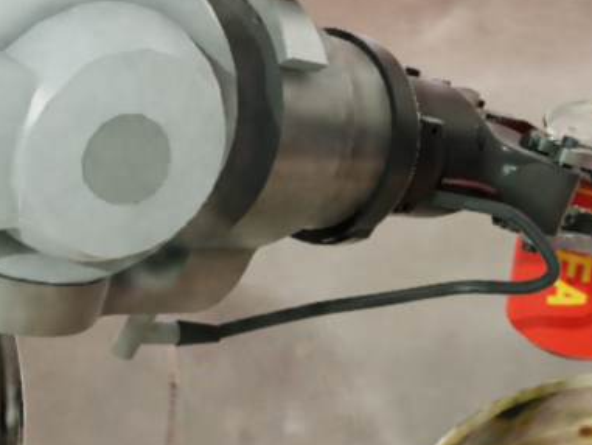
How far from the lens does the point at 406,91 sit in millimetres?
392

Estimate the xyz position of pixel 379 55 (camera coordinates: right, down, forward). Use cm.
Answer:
(2.6, -5.2, 39.4)

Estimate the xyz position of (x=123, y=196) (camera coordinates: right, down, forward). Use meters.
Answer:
(-0.040, -0.006, 0.297)

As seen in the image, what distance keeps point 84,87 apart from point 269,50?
0.077m

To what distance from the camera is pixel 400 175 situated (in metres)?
0.390

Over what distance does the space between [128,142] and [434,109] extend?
154mm

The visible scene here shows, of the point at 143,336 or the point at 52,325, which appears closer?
the point at 52,325

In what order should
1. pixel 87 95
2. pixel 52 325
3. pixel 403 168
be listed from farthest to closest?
1. pixel 403 168
2. pixel 52 325
3. pixel 87 95

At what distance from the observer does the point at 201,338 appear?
1.387 feet

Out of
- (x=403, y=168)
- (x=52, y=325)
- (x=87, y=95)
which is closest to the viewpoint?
(x=87, y=95)

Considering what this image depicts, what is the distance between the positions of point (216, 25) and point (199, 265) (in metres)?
0.081

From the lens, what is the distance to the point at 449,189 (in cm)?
43.0

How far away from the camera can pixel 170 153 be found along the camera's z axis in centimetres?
30.1

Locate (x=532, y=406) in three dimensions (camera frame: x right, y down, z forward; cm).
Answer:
(16.4, 12.8, 87.4)

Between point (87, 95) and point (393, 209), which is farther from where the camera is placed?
point (393, 209)

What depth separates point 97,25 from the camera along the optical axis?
28.8 cm

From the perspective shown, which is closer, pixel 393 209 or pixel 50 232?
pixel 50 232

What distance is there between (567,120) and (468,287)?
0.132 m

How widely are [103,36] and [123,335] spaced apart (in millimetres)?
150

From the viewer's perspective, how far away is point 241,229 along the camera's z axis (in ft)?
1.174

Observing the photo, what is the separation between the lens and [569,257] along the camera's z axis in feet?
1.741

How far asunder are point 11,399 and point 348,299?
0.187 m

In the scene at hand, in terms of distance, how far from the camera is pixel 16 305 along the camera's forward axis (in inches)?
12.50
